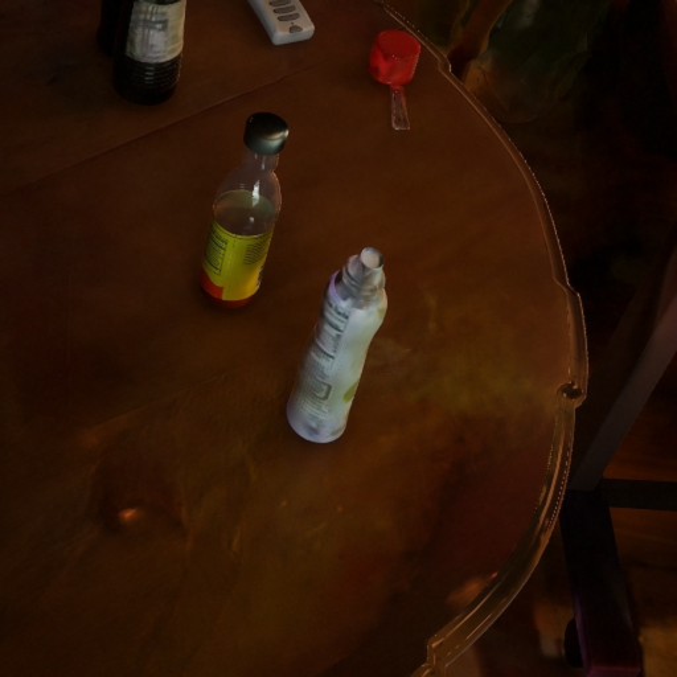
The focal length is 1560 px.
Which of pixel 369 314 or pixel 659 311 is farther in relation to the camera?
pixel 659 311

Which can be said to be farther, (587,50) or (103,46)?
(587,50)

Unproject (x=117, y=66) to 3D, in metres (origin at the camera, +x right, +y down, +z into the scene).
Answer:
(-0.217, -0.267, 1.529)

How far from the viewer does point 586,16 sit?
252.0 centimetres

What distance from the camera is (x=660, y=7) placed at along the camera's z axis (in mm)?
1915

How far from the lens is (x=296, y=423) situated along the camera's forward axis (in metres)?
1.318

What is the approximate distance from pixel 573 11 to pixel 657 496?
0.818m

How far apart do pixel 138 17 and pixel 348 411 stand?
0.445 m

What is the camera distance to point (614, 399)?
2.001 m

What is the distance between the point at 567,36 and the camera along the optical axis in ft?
8.308

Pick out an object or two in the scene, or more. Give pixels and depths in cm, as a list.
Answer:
- white spray bottle [321, 414]: 129.5 cm
- red cup [384, 58]: 163.0 cm
- clear glass bottle [239, 232]: 132.1 cm
- dark bottle [159, 48]: 149.5 cm

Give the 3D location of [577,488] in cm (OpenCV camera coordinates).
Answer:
(32.9, 20.7, 215.0)

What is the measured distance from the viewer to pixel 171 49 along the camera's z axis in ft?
4.936

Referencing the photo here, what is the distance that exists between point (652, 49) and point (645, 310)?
0.690 meters

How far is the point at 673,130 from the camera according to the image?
2.643 m

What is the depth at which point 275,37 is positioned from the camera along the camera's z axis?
1.645 metres

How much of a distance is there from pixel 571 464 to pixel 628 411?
0.487 ft

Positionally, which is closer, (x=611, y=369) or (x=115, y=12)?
(x=115, y=12)
